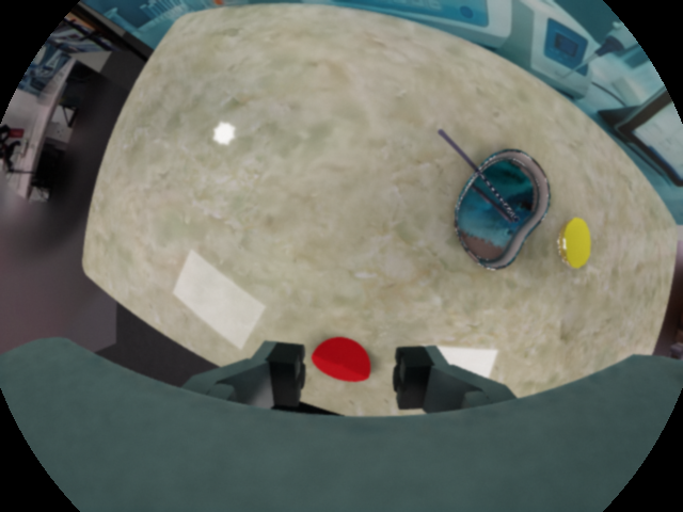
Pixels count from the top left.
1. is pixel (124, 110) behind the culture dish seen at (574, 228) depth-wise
yes
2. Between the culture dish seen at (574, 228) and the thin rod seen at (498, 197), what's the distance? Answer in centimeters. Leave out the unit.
17.0
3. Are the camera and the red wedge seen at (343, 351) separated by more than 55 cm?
no
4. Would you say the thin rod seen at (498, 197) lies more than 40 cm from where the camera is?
no
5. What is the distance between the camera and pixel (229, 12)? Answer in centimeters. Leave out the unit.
32.1
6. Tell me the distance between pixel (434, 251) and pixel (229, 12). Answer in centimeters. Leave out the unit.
63.6
